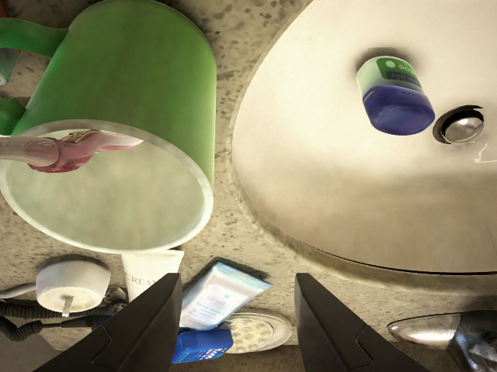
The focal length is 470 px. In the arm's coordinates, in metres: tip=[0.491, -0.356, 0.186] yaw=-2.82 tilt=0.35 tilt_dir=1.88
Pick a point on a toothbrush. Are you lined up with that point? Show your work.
Toothbrush: at (81, 143)
Where the gripper would land: (242, 47)
Gap right in the image ≈ -0.046 m
Gap up in the image ≈ 0.030 m (as if seen from straight overhead; perspective puts the point's pixel below the landing spot)
Image right, in the arm's axes = (cos(yaw), sin(yaw)) = (cos(-2.82), sin(-2.82)) = (-0.949, -0.316)
Image up, in the arm's axes = (-sin(yaw), cos(yaw)) = (0.316, -0.949)
Move = gap right · image right + gap up · image up = -0.046 · (-0.949, -0.316) + 0.030 · (0.316, -0.949) = (0.053, -0.014) m
New position = tip + move = (0.491, -0.356) + (0.053, -0.014) = (0.544, -0.370) m
Length of the move = √(0.053² + (-0.014)²) = 0.055 m
Lined up (within 0.02 m)? 0.055 ≥ 0.02, so no
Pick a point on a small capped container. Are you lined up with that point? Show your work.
Small capped container: at (390, 102)
Where the gripper would land: (242, 47)
Gap right in the image ≈ 0.106 m
Gap up in the image ≈ -0.094 m
Image right, in the arm's axes = (cos(yaw), sin(yaw)) = (cos(-2.82), sin(-2.82)) = (-0.949, -0.316)
Image up, in the arm's axes = (-sin(yaw), cos(yaw)) = (0.316, -0.949)
Move = gap right · image right + gap up · image up = 0.106 · (-0.949, -0.316) + (-0.094) · (0.316, -0.949) = (-0.130, 0.056) m
New position = tip + move = (0.491, -0.356) + (-0.130, 0.056) = (0.361, -0.300) m
Length of the move = √((-0.130)² + 0.056²) = 0.142 m
Lined up (within 0.02 m)? 0.142 ≥ 0.02, so no
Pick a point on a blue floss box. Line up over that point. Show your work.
Blue floss box: at (188, 349)
Where the gripper would land: (242, 47)
Gap right in the image ≈ -0.049 m
Gap up in the image ≈ -0.271 m
Image right, in the arm's axes = (cos(yaw), sin(yaw)) = (cos(-2.82), sin(-2.82)) = (-0.949, -0.316)
Image up, in the arm's axes = (-sin(yaw), cos(yaw)) = (0.316, -0.949)
Move = gap right · image right + gap up · image up = -0.049 · (-0.949, -0.316) + (-0.271) · (0.316, -0.949) = (-0.039, 0.273) m
New position = tip + move = (0.491, -0.356) + (-0.039, 0.273) = (0.452, -0.083) m
Length of the move = √((-0.039)² + 0.273²) = 0.276 m
Lined up before the move (within 0.02 m)? 0.276 ≥ 0.02, so no
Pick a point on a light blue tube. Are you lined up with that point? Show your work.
Light blue tube: at (204, 308)
Where the gripper would land: (242, 47)
Gap right in the image ≈ -0.034 m
Gap up in the image ≈ -0.241 m
Image right, in the arm's axes = (cos(yaw), sin(yaw)) = (cos(-2.82), sin(-2.82)) = (-0.949, -0.316)
Image up, in the arm's axes = (-sin(yaw), cos(yaw)) = (0.316, -0.949)
Move = gap right · image right + gap up · image up = -0.034 · (-0.949, -0.316) + (-0.241) · (0.316, -0.949) = (-0.044, 0.239) m
New position = tip + move = (0.491, -0.356) + (-0.044, 0.239) = (0.447, -0.117) m
Length of the move = √((-0.044)² + 0.239²) = 0.243 m
Lined up (within 0.02 m)? 0.243 ≥ 0.02, so no
